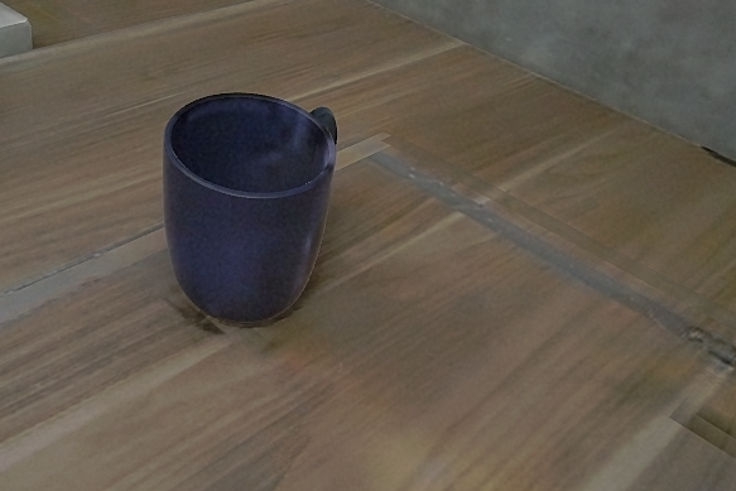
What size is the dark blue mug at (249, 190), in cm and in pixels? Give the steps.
True size ~ 12.4 cm
Edges: (249, 93), (249, 323)
Size in pixels = 323 - 93 = 230 px
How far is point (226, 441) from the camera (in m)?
0.360
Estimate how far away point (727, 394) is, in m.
0.418
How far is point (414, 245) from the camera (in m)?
0.492
